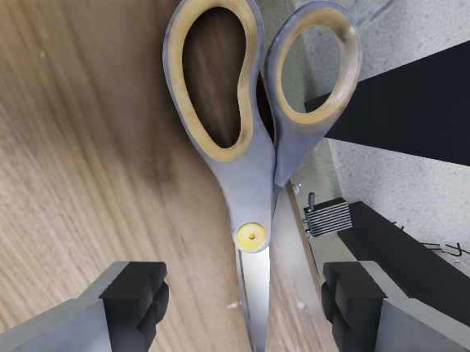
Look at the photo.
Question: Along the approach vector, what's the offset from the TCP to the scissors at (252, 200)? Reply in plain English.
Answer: Along where the gripper points, the separation between its tips and the scissors at (252, 200) is 3.5 cm.

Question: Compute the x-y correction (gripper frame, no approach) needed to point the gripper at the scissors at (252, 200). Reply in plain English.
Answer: Aligning the claw with the scissors at (252, 200) in the gripper's frame takes 0.3 cm right and 1.4 cm up.

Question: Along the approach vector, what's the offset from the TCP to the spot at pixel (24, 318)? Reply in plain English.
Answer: Along where the gripper points, the separation between its tips and the spot at pixel (24, 318) is 4.6 cm.

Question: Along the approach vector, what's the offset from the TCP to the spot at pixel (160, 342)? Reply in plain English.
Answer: Along where the gripper points, the separation between its tips and the spot at pixel (160, 342) is 4.6 cm.

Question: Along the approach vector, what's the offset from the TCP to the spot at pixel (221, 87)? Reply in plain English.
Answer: Along where the gripper points, the separation between its tips and the spot at pixel (221, 87) is 4.6 cm.

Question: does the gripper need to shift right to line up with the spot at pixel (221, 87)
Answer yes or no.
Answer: no

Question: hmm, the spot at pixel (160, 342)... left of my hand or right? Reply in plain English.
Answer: Relative to my fingers, the spot at pixel (160, 342) is on my left.

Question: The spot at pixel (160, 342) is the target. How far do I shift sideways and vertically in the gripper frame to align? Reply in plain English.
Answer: The alignment correction needed for the spot at pixel (160, 342) in the gripper's own frame is 5.4 cm left and 8.2 cm down.

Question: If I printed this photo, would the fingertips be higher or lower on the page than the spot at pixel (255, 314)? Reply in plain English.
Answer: In the photo, the fingertips appear higher than the spot at pixel (255, 314).

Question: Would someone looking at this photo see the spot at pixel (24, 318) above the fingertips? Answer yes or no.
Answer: No.

